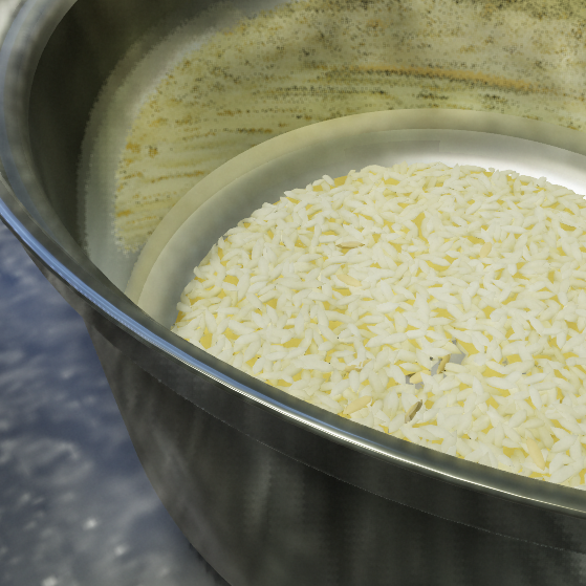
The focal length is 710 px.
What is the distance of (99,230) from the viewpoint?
0.141 metres

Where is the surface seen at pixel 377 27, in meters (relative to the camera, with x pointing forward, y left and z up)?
(0.192, -0.023, 0.071)

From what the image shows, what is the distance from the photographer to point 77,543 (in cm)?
14.6

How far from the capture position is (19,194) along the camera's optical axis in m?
0.082

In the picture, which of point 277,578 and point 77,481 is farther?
point 77,481

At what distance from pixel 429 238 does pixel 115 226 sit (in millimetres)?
85

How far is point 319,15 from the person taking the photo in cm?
18.4

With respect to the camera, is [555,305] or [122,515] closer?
[122,515]

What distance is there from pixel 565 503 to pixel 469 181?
0.566ft

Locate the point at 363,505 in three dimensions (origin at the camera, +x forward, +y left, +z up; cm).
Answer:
(6.9, -0.7, -2.1)

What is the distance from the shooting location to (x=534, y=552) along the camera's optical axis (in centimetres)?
6.5

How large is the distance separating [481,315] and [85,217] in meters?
0.097

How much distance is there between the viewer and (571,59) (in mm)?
193

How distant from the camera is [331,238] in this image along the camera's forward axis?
0.627ft

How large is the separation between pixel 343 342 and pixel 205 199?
0.056m

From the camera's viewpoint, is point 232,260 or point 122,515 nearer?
point 122,515

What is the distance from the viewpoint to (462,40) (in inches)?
7.75
